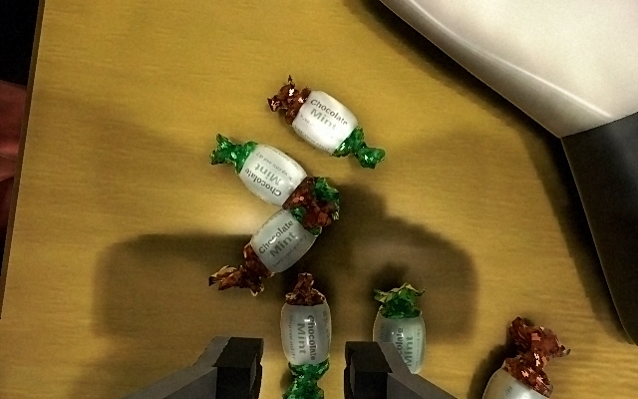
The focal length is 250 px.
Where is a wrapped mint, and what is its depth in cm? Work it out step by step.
Pixel: (312, 359)
Opposite edges: (281, 335), (330, 335)
Size in the image = 330 - 281 = 49 px
True size ≈ 1.8 cm
Depth = focal length · true size / size in the image = 250 · 1.8 / 49 = 9.2 cm
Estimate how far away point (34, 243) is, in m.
0.100
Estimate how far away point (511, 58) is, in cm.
8.6
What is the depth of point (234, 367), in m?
0.061
